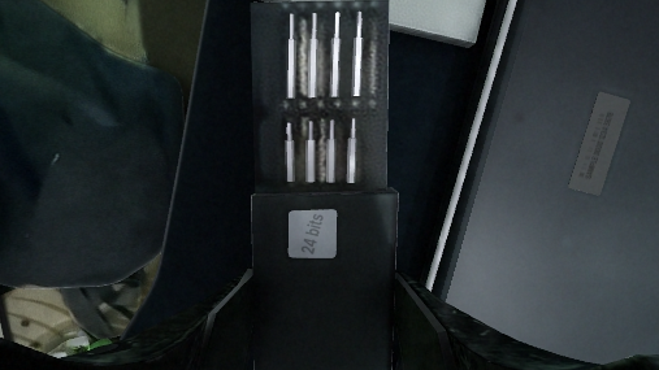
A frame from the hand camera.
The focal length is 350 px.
[request] What's the depth of the dark grey screwdriver case at (343, 57) in this frame, in meters?
[reply] The dark grey screwdriver case at (343, 57) appears at a camera distance of 0.127 m.
[request] How far into the scene is the surface at (74, 66), counting from the camera, in meters?
[reply] The distance between the lens and the surface at (74, 66) is 0.326 m.
[request] From this vantage point, how far off is the surface at (263, 172), in meters?
[reply] From the lens, the surface at (263, 172) is about 0.132 m away.
[request] Camera distance of the surface at (371, 143), in meters?
[reply] From where the picture was taken, the surface at (371, 143) is about 0.132 m away.
[request] Depth of the surface at (221, 300) from the viewer, in meters?
[reply] In camera coordinates, the surface at (221, 300) has a depth of 0.104 m.
[request] Estimate the extra distance from the camera to the surface at (53, 281) compared with the surface at (350, 251). [meters]
[reply] In this image, the surface at (53, 281) is behind the surface at (350, 251) by roughly 0.211 m.
